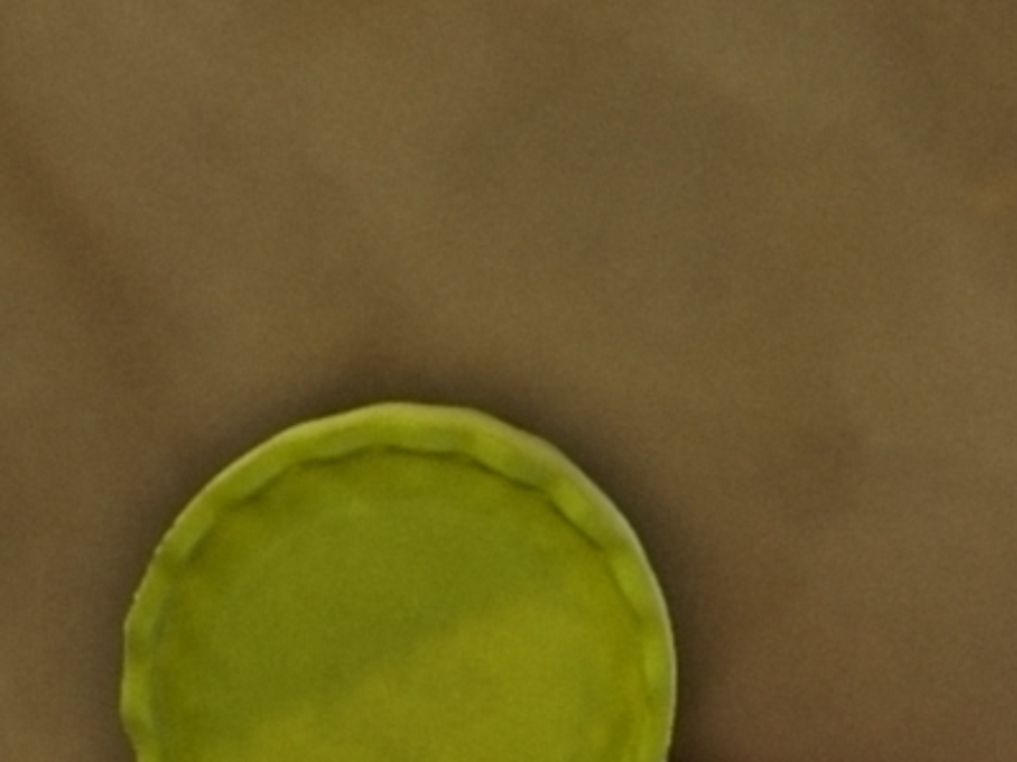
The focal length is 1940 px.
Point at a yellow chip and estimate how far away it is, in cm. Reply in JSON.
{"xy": [439, 638], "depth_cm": 11.3}
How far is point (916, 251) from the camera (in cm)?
12.5
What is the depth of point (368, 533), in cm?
11.2
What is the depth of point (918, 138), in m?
0.123
